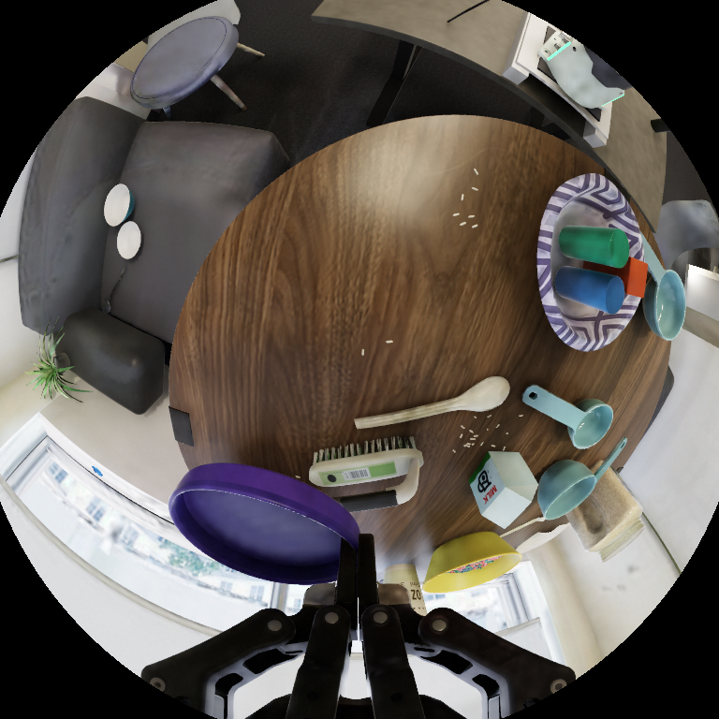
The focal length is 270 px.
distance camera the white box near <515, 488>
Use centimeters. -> 21.2
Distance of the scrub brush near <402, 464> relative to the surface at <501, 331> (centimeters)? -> 14.6
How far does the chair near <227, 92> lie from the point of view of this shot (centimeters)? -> 65.5
